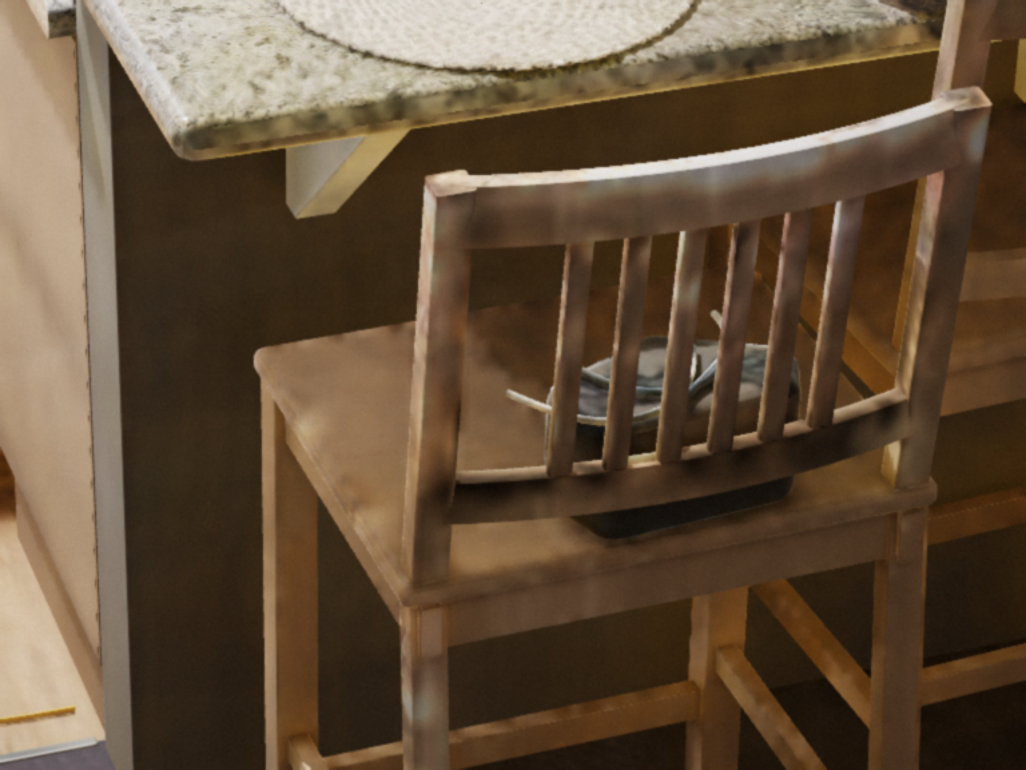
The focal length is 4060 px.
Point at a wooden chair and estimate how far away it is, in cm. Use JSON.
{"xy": [862, 473], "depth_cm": 341.7}
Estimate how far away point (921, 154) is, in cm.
316.2
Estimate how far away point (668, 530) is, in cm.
333.8
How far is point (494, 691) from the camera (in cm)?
417.6
